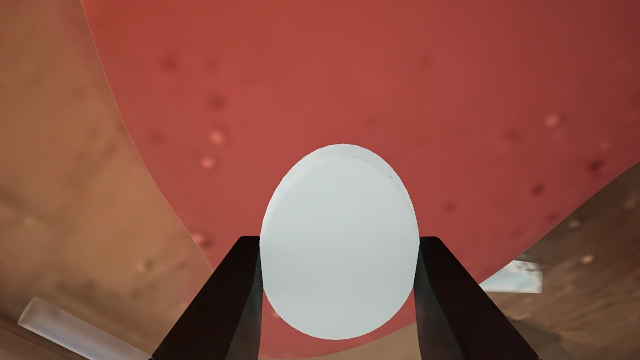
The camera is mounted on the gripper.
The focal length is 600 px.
Relative to the camera, the surface at (157, 135) sits at a depth of 114 mm.
Taking the surface at (348, 200) as the reference, the surface at (265, 338) is farther away by 49 mm.
Relative to the camera, the clear plastic rod at (56, 331) is deeper than the surface at (502, 249) by 26 mm.
The surface at (523, 132) sits 116 mm from the camera.
Seen from the camera, the surface at (427, 186) lies at a depth of 124 mm.
The z-distance from the camera to the surface at (226, 229) is 129 mm.
The real-world distance between the surface at (226, 229) and the clear plastic rod at (56, 331) is approximately 68 mm.
